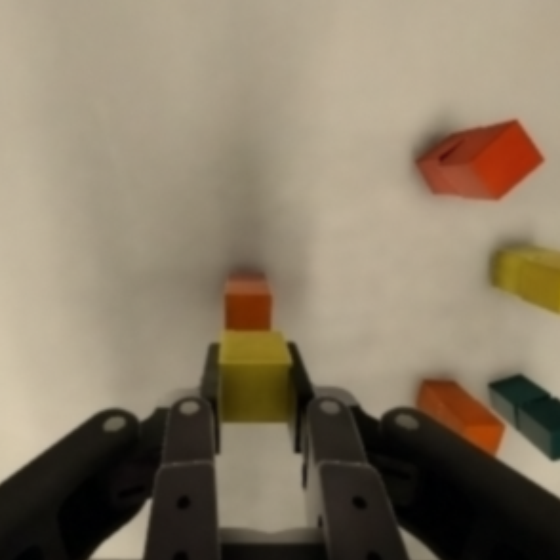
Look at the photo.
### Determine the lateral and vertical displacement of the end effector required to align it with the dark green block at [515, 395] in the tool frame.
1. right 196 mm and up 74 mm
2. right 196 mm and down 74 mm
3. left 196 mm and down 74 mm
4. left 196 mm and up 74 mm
2

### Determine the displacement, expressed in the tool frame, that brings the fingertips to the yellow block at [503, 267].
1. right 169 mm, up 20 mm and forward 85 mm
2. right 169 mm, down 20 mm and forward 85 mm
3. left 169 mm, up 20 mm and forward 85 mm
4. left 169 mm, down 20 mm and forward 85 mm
1

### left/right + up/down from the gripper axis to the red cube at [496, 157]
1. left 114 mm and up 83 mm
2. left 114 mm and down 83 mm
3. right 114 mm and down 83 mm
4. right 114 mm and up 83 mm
4

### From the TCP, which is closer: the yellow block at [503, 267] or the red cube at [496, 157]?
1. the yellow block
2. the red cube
2

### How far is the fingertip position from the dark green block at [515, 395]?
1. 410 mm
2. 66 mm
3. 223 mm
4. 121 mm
3

